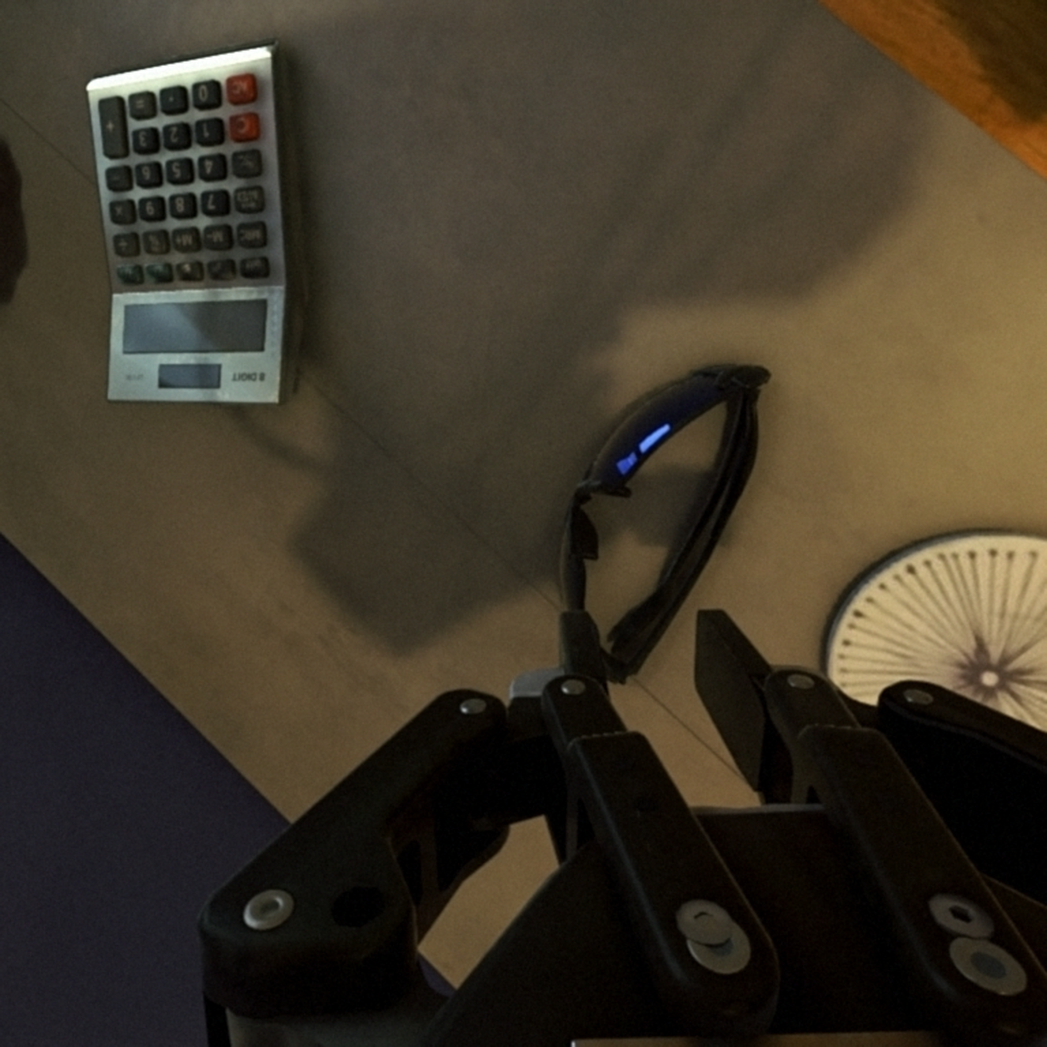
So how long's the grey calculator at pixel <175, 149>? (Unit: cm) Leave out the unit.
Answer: 14.4
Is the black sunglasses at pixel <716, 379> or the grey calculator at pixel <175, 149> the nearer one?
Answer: black sunglasses
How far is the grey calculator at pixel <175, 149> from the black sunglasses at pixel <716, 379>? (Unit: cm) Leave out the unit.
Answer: 24.7
